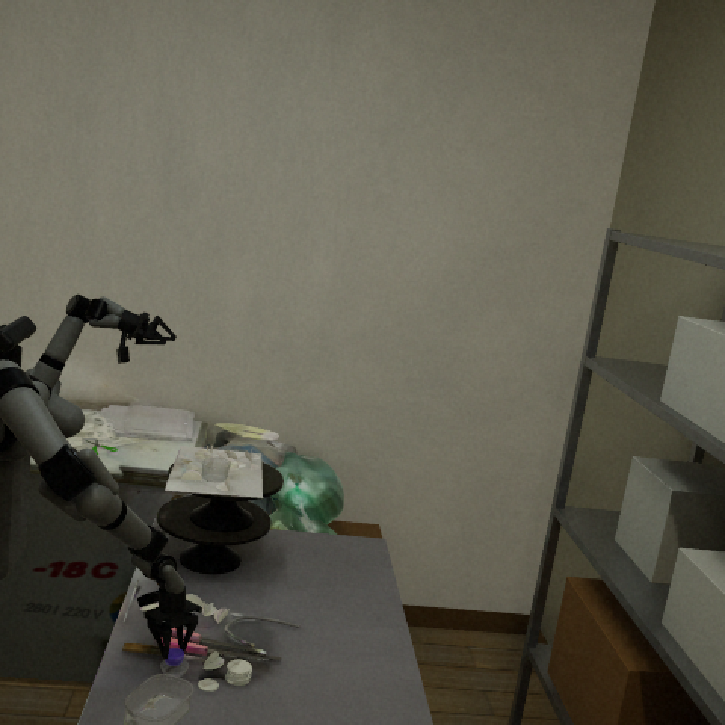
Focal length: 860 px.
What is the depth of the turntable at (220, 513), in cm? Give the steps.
True span ≈ 16.1 cm
Edge pixels: (191, 511), (252, 516)
Span in the image = √((252 − 191)² + (516 − 511)²) = 61 px
Depth = focal length × true span ÷ span in the image = 860 × 16.1 ÷ 61 = 227.0 cm
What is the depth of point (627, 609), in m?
1.956
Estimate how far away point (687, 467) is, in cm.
221.7
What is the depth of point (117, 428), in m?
3.115
